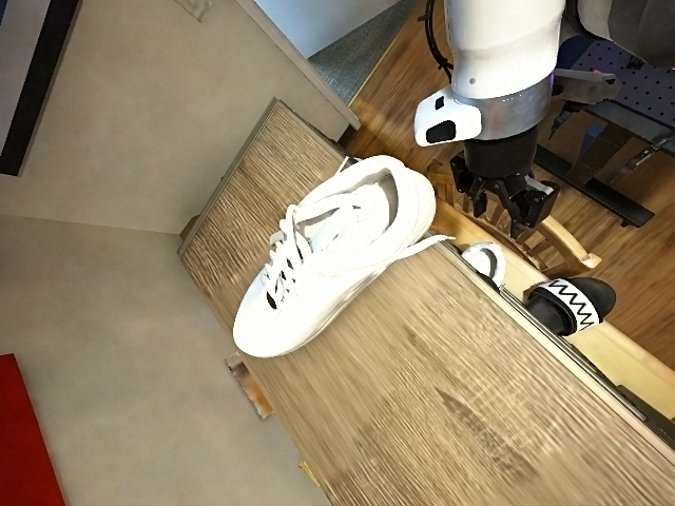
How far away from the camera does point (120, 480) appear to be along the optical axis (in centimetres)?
63.7

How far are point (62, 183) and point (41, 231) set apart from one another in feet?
0.577

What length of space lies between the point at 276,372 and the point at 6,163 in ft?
3.616

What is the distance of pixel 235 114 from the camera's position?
4.194 feet

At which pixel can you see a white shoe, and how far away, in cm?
(369, 226), 31.4 cm

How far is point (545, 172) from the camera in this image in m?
1.415

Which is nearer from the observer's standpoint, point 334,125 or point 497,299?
point 497,299

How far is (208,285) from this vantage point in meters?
0.470

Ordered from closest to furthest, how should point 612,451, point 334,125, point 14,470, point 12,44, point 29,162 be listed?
point 612,451 → point 14,470 → point 12,44 → point 29,162 → point 334,125

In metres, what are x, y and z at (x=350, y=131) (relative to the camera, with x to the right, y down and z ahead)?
(0.083, -0.766, 1.867)

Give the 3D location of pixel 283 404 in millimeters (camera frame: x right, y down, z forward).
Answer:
(-72, 200, 392)

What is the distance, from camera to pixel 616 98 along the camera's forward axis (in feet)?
2.228

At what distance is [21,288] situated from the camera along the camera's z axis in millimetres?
823

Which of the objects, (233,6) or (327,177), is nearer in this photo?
(327,177)

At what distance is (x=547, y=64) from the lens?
250 mm

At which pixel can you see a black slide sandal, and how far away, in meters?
(577, 311), 0.690 meters

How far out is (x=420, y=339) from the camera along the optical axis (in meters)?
0.311

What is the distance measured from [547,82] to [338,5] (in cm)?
200.7

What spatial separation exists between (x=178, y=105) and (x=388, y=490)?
4.252 feet
